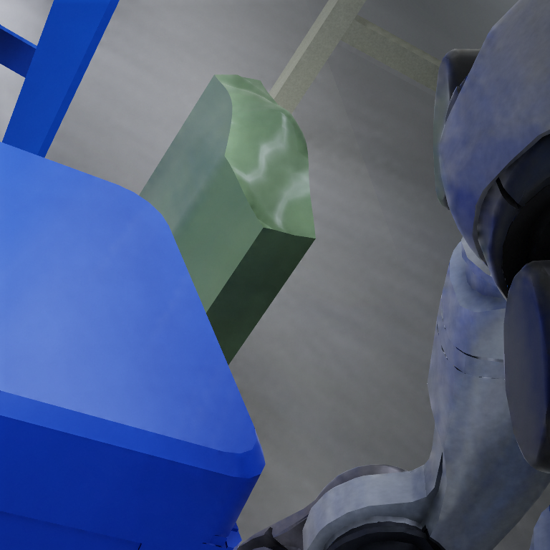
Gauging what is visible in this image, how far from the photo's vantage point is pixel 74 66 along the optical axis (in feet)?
5.16

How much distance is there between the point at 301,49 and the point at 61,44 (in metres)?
1.06

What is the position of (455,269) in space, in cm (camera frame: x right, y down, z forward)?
(10.5, -0.3, 92.1)

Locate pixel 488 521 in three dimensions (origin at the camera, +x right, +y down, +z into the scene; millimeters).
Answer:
(130, 151, 971)

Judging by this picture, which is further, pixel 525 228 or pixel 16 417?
pixel 16 417

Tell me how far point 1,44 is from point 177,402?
1.13 metres

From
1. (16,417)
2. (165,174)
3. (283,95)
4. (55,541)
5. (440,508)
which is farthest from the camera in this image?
(283,95)

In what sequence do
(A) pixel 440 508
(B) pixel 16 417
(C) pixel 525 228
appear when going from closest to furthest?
(C) pixel 525 228 → (B) pixel 16 417 → (A) pixel 440 508

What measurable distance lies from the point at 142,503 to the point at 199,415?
57 millimetres

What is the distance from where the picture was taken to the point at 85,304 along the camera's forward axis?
2.828ft

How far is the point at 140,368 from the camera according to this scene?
839mm

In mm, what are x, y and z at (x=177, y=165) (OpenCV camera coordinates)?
(-100, -113, 1637)

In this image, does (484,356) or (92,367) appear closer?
(92,367)

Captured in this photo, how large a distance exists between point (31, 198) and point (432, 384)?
0.26 meters

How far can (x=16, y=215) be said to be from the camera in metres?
0.90

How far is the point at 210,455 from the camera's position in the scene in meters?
0.81

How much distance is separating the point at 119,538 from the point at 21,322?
4.81 inches

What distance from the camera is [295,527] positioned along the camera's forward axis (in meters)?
1.04

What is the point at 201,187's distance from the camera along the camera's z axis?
4.992 ft

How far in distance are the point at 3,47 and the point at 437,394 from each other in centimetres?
107.8

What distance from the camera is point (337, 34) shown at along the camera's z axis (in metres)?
2.56

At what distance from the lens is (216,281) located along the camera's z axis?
4.760ft

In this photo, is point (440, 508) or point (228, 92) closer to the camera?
point (440, 508)
